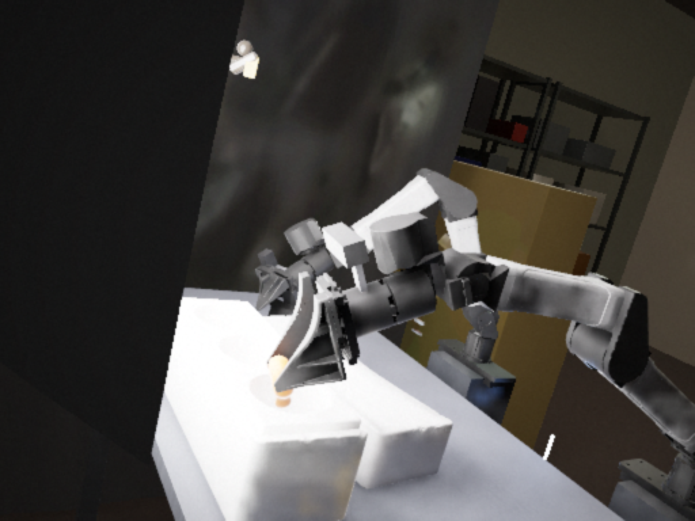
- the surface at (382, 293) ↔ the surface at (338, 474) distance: 21.0 centimeters
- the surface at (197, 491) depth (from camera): 68.6 centimeters
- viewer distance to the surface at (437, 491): 80.9 centimeters
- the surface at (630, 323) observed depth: 75.8 centimeters
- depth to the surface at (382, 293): 67.7 centimeters
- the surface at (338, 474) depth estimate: 67.2 centimeters
